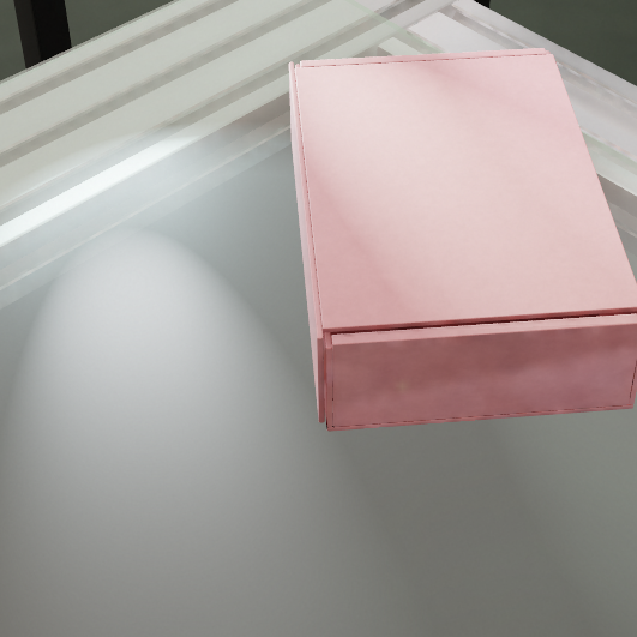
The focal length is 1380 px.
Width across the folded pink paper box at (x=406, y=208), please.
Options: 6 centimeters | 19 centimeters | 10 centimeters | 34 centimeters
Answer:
10 centimeters
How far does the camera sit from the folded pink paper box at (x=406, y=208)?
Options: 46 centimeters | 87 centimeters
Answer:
46 centimeters
